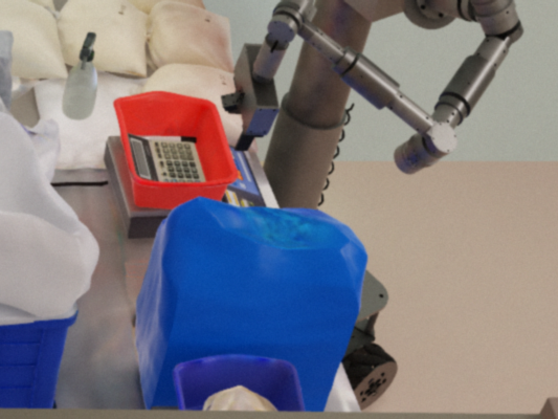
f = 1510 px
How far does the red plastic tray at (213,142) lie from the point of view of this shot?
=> 10 ft
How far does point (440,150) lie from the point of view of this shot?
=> 9 ft
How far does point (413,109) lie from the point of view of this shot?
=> 9 ft
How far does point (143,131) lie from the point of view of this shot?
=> 11 ft
